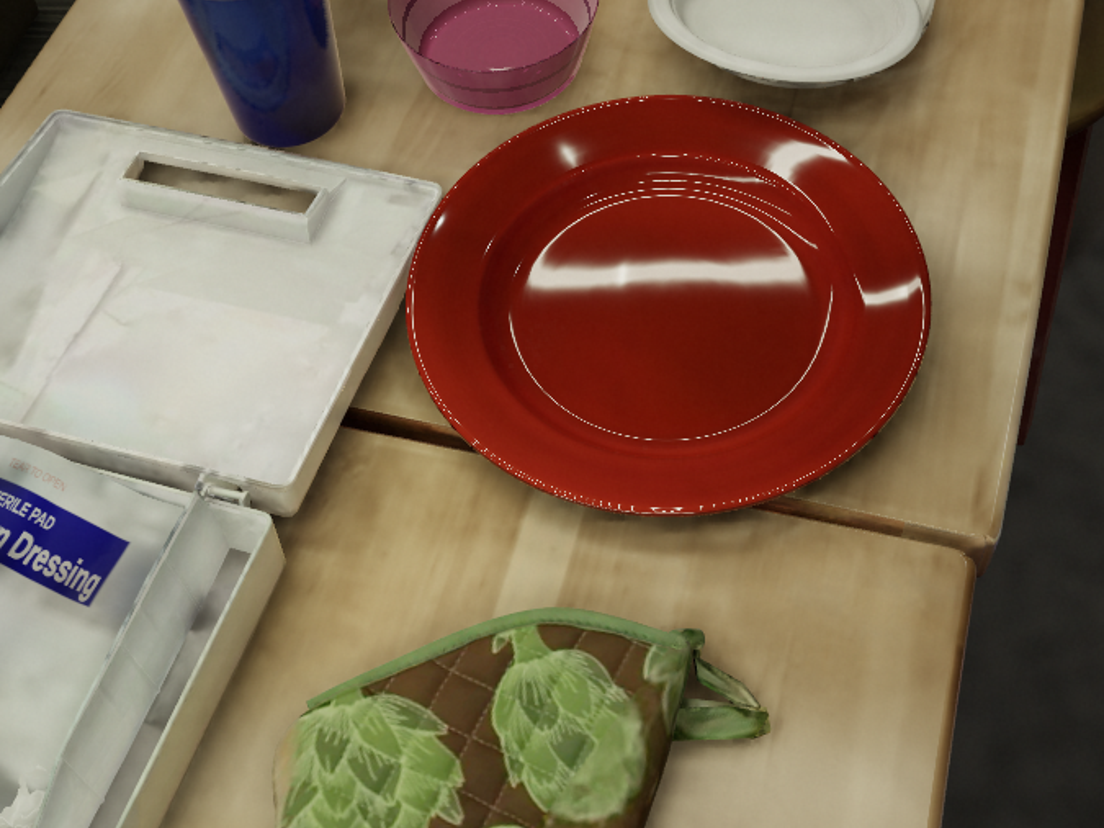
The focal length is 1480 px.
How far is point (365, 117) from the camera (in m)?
0.846
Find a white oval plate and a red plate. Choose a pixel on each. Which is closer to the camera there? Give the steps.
White oval plate: at (756, 35), depth ≈ 83.4 cm
Red plate: at (709, 365), depth ≈ 73.3 cm
Compare the depths: 73.3 < 83.4
Answer: red plate
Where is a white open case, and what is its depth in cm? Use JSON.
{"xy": [141, 324], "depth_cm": 75.5}
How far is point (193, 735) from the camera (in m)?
0.622
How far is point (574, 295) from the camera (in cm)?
76.2
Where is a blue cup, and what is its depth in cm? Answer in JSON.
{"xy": [257, 71], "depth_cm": 77.7}
